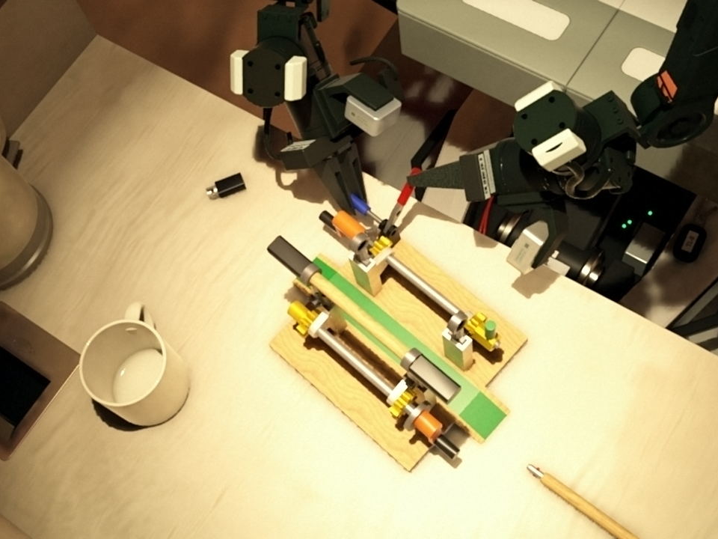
proximity winner the surface at 567,302 vs the surface at 687,319:
The surface at 567,302
Euclidean the pinion near 478,332–the surface at 425,127:
110 cm
closer to viewer the white mug near 126,374 vs the surface at 425,127:
The white mug near 126,374
farther from camera (the surface at 497,0 vs the pinion near 478,332):
The surface at 497,0
d(the white mug near 126,374, the surface at 186,462):
12 cm
the surface at 567,302–the surface at 497,0 distance:
39 cm
the surface at 474,260 range from camera:
103 cm
